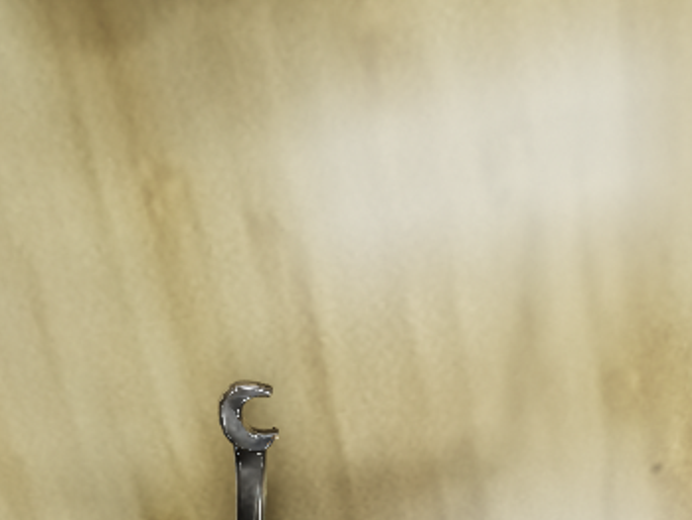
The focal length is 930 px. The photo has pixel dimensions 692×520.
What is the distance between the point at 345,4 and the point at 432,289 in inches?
1.89

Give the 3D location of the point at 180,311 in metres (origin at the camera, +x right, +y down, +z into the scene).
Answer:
(-0.028, 0.009, 0.157)

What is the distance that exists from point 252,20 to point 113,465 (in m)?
0.081

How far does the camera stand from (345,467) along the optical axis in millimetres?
168

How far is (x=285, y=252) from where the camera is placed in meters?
0.156

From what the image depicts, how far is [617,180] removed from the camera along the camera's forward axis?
0.158 metres

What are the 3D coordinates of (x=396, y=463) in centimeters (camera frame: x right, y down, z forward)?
(0.9, 3.7, 16.9)

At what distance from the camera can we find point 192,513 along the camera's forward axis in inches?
6.62

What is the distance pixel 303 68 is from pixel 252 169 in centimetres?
1.8

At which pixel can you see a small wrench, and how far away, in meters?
(254,451), 0.162 meters

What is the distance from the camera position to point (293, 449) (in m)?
0.166

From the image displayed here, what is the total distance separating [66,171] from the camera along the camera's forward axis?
5.89 inches

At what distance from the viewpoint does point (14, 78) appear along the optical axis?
5.71 inches

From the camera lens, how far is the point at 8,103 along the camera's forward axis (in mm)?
146

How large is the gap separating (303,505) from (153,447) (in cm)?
3.0
